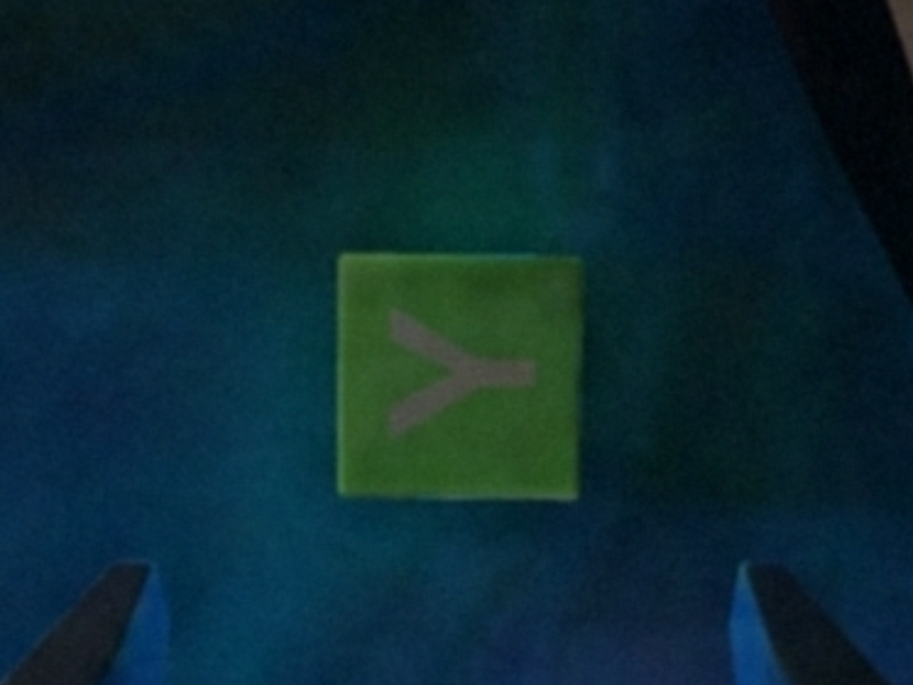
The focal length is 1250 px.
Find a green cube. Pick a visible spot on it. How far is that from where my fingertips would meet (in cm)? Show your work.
Where the fingertips would meet: at (448, 595), depth ≈ 13.1 cm
Green cube: at (461, 412), depth ≈ 15.2 cm
Forward = object depth − fingertip depth = 15.2 − 13.1 = 2.1 cm
Right of the fingertips ≈ 0.1 cm
Down from the fingertips ≈ -1.9 cm
Total distance = √(forward² + right² + down²) = √(2.1² + 0.1² + (-1.9)²) = 2.8 cm
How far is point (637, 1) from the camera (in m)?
0.177
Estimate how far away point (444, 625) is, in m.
0.184
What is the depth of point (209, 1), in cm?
17.7
